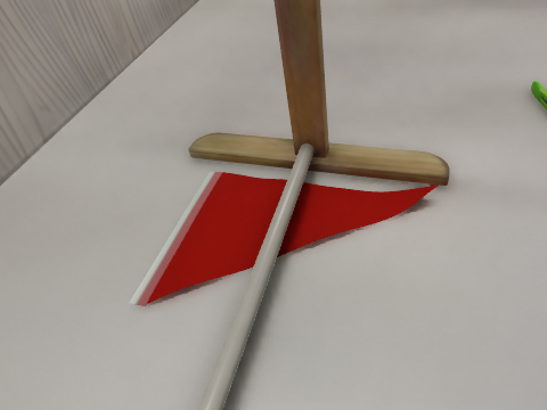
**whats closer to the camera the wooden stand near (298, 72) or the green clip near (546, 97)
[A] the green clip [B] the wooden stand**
B

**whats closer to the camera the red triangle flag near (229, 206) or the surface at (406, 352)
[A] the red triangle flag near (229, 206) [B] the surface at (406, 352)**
B

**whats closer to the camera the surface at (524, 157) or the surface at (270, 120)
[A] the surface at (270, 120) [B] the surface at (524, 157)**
B

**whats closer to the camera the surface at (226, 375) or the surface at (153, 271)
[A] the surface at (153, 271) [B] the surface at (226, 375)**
B

